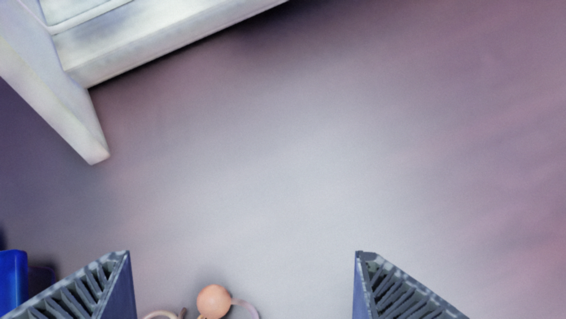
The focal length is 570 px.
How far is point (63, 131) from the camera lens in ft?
0.861

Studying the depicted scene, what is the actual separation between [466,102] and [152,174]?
0.529ft

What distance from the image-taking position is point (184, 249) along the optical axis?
27.5cm

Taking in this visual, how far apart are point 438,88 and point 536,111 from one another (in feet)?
0.158

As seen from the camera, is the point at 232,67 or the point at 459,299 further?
the point at 232,67

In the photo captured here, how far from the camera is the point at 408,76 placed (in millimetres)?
288

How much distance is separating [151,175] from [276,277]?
0.081 m

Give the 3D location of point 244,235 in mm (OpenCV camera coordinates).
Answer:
(-19, 37, 274)

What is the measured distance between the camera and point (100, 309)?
11.4cm

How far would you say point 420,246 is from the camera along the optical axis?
26.6 centimetres

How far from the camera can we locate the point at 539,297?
25.6 cm

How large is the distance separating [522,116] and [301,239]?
0.124m

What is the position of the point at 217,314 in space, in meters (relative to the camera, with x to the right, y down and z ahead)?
(-0.029, 0.069, 0.253)

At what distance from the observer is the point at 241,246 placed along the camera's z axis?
0.895 ft

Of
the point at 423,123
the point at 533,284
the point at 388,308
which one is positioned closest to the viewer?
the point at 388,308

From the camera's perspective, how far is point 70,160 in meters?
0.291

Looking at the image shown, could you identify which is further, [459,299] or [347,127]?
[347,127]

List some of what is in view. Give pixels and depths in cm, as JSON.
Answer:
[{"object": "beige keychain", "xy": [216, 307], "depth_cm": 25.2}]
